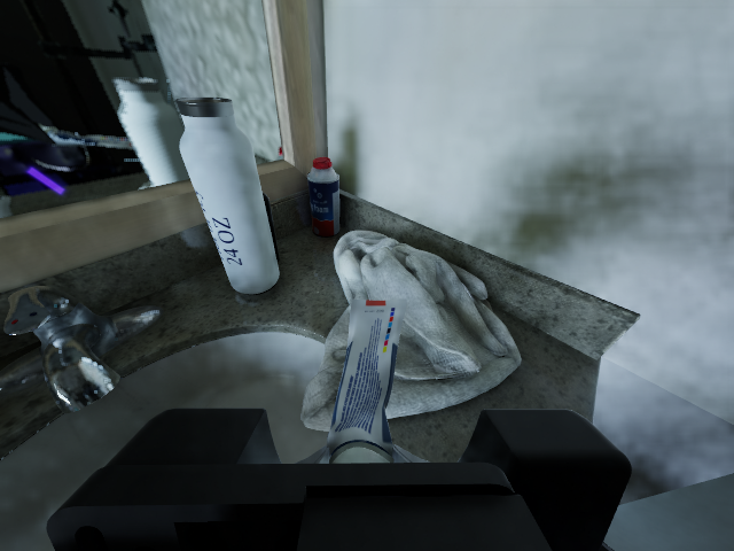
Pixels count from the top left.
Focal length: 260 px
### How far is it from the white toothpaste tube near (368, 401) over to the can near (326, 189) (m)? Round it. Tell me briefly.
0.41 m or so.

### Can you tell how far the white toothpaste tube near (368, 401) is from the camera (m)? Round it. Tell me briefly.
The depth is 0.16 m.

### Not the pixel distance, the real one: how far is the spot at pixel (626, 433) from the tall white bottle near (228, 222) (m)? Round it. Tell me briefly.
Best guess: 0.63 m.

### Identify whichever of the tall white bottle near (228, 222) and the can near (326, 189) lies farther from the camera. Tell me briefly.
That would be the can.

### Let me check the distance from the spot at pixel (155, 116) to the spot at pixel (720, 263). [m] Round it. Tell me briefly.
They're about 0.64 m apart.

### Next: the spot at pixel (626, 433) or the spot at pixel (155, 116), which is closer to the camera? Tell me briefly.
The spot at pixel (155, 116), it seems.

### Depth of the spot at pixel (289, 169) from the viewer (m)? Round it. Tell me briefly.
The depth is 0.47 m.

